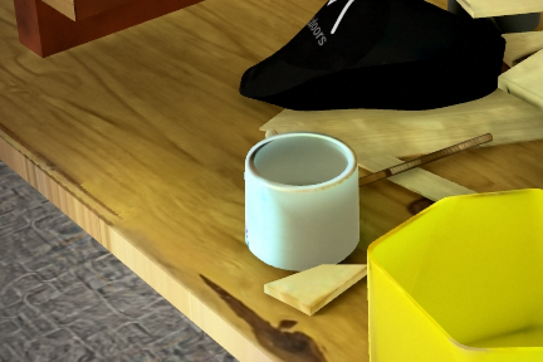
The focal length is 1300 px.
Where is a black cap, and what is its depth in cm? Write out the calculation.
Location: (397, 50)
Opposite edges: (270, 55), (504, 55)
Span in the image = 504 − 270 = 234 px
Actual span ≈ 23.9 cm
Depth = focal length × actual span ÷ span in the image = 1300 × 23.9 ÷ 234 = 132.8 cm
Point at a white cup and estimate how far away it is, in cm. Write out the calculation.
Location: (302, 187)
Opposite edges: (245, 201), (359, 201)
Span in the image = 359 − 245 = 114 px
Actual span ≈ 9.6 cm
Depth = focal length × actual span ÷ span in the image = 1300 × 9.6 ÷ 114 = 109.5 cm
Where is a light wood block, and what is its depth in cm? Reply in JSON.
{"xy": [537, 77], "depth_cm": 133.6}
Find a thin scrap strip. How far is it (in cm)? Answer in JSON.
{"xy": [431, 182], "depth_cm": 120.9}
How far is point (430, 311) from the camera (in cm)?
99.3
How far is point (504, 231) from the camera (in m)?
0.977
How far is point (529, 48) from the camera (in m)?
1.418
